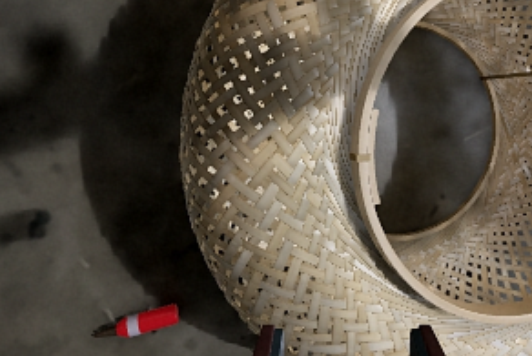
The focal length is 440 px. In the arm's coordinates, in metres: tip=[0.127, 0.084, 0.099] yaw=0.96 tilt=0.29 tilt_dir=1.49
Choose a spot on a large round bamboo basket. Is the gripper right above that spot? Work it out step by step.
Large round bamboo basket: at (325, 52)
Where the gripper would land: (289, 249)
Error right in the picture ≈ 0.021 m
Error up in the picture ≈ 0.118 m
Picture right, in the arm's axes = (cos(yaw), sin(yaw)) = (cos(0.96), sin(0.96)) = (0.574, 0.819)
Picture up, in the arm's axes = (-sin(yaw), cos(yaw)) = (-0.819, 0.574)
Move = error right × picture right + error up × picture up = 0.021 × (0.574, 0.819) + 0.118 × (-0.819, 0.574) = (-0.085, 0.085) m
New position = tip + move = (0.127, 0.084) + (-0.085, 0.085) = (0.042, 0.169) m
Distance to move = √((-0.085)² + 0.085²) = 0.120 m
Lined up (within 0.02 m)? 0.120 ≥ 0.02, so no
